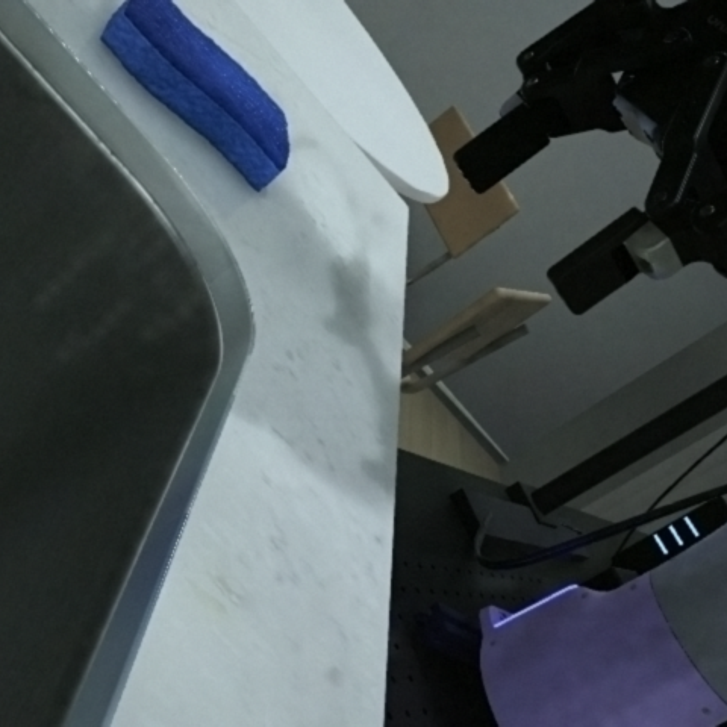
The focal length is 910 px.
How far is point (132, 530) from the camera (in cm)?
28.9
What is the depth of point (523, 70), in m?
0.385
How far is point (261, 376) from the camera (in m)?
0.372
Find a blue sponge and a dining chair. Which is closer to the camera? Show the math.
Blue sponge: pixel (214, 106), depth ~ 46.8 cm
Dining chair: pixel (459, 341), depth ~ 159.2 cm
Depths: 46.8 < 159.2
Answer: blue sponge
